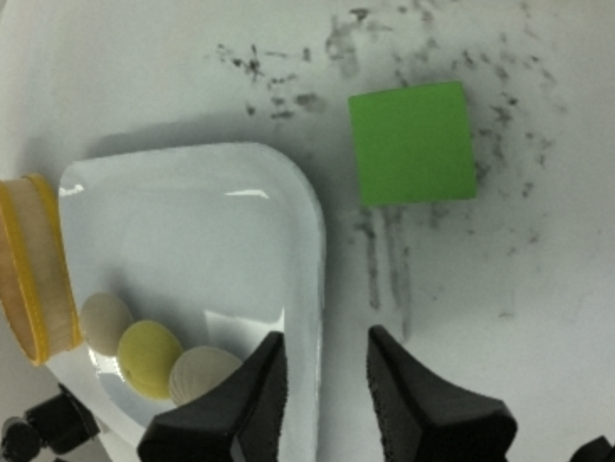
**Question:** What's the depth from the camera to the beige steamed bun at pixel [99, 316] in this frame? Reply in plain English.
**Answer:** From where the picture was taken, the beige steamed bun at pixel [99, 316] is about 6.8 inches away.

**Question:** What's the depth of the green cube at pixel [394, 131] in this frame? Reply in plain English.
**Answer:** From where the picture was taken, the green cube at pixel [394, 131] is about 3.2 inches away.

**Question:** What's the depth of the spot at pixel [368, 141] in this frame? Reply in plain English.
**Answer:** From where the picture was taken, the spot at pixel [368, 141] is about 3.4 inches away.

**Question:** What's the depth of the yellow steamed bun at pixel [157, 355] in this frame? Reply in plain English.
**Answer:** From where the picture was taken, the yellow steamed bun at pixel [157, 355] is about 6.2 inches away.

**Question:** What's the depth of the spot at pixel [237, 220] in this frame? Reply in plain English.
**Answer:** From where the picture was taken, the spot at pixel [237, 220] is about 5.7 inches away.

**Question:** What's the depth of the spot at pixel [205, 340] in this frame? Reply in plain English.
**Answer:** From where the picture was taken, the spot at pixel [205, 340] is about 6.8 inches away.

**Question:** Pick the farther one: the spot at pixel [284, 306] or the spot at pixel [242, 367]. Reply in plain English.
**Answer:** Of the spot at pixel [284, 306] and the spot at pixel [242, 367], the more remote from the camera is the spot at pixel [284, 306].

